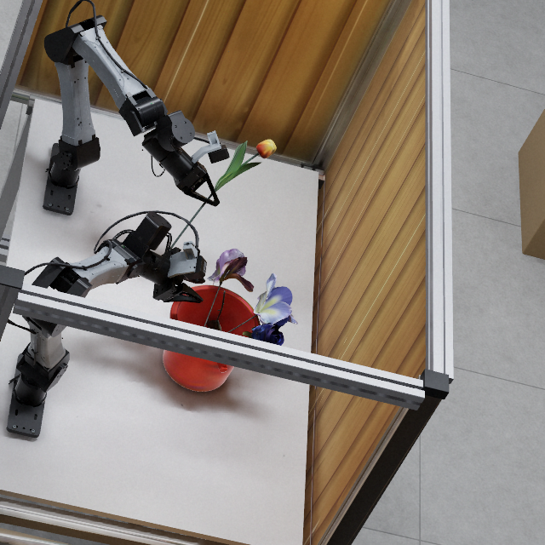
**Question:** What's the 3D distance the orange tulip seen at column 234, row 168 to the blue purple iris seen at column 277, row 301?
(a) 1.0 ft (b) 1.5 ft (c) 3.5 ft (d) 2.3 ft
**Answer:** a

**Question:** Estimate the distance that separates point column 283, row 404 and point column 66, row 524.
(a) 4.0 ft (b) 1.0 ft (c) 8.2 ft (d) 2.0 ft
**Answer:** d

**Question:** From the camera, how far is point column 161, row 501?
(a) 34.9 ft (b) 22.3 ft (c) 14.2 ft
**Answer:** c

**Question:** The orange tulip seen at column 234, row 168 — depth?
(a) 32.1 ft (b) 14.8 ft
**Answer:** b

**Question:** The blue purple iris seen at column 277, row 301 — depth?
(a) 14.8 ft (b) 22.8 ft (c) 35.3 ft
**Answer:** a

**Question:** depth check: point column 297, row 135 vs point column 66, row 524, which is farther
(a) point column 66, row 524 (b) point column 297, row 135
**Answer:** b

